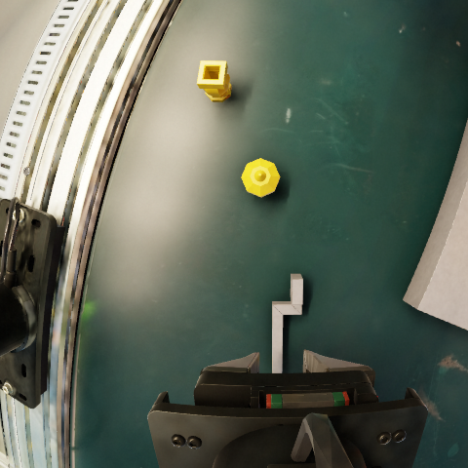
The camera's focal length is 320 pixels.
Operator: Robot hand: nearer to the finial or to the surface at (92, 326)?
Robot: The finial.
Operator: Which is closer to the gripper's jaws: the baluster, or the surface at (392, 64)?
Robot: The baluster.
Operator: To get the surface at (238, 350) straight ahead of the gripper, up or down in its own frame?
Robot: Down.
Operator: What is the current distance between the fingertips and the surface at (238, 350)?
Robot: Approx. 2.4 in.
